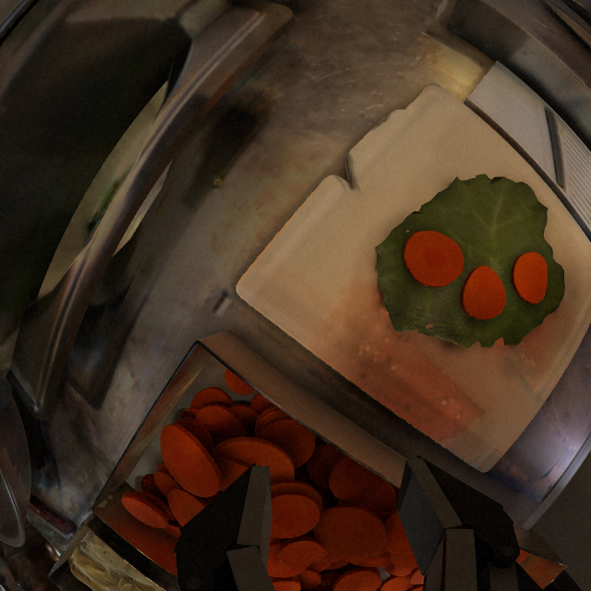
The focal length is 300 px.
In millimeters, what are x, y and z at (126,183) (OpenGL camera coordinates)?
(-71, 47, -107)

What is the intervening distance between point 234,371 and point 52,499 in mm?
314

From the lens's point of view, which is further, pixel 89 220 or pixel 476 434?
pixel 89 220

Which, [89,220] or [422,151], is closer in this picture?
[422,151]

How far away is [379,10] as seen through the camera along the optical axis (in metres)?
0.171

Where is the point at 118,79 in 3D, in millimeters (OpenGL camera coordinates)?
(-76, 93, -91)

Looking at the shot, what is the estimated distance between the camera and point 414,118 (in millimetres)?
161

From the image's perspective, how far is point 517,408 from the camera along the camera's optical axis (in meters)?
0.153

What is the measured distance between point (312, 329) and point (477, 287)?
99mm

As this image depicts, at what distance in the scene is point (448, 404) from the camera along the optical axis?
0.158 meters

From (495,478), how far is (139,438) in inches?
9.65

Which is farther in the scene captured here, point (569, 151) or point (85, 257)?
point (569, 151)

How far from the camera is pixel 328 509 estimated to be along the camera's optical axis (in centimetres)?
14.5

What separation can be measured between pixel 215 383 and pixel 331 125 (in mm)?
181

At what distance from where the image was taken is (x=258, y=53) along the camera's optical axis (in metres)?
0.101

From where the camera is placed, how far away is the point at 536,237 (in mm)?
149

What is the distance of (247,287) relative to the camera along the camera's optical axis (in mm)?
170
